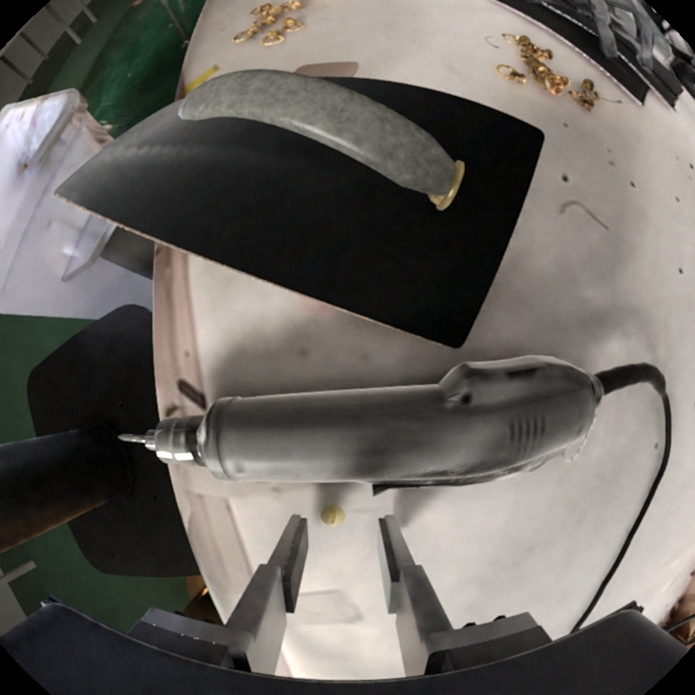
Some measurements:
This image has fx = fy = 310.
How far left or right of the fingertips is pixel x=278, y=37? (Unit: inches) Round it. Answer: left by 2 inches
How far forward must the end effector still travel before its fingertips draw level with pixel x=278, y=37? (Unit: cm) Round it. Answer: approximately 1 centimetre
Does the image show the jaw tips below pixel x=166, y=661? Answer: no
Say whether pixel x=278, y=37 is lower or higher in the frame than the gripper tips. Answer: higher
